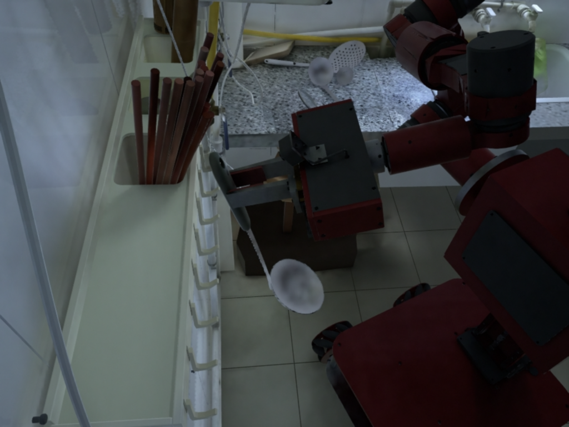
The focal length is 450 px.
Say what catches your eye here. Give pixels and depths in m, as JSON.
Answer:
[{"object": "white cable", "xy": [257, 103], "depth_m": 0.997}, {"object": "steel perforated skimmer", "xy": [358, 44], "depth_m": 1.581}, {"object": "small steel ladle", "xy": [345, 78], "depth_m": 1.547}, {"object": "cream wall rack", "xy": [95, 227], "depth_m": 0.366}, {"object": "dark handled steel ladle", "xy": [302, 295], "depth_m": 0.731}]

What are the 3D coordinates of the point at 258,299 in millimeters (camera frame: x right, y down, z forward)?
(-112, 366, 1934)

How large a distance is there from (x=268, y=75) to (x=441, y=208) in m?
1.211

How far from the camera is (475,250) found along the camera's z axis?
0.932 m

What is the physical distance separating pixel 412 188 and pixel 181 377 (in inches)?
87.18

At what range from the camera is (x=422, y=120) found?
103.3 centimetres

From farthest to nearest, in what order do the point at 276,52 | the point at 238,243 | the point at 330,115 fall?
the point at 238,243 → the point at 276,52 → the point at 330,115

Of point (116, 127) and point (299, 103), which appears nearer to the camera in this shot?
point (116, 127)

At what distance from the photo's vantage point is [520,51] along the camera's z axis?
16.17 inches

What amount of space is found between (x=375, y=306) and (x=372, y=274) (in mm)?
159

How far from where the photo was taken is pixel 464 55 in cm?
54.4

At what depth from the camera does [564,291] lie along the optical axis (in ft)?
2.507

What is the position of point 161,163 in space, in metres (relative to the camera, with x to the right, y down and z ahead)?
(-0.105, -0.043, 0.388)

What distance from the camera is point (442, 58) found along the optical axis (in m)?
0.551

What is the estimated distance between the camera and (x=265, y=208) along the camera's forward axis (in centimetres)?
209.0

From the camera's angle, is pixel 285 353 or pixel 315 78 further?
pixel 285 353

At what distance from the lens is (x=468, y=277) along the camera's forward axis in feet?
3.240

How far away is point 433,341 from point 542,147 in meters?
1.104
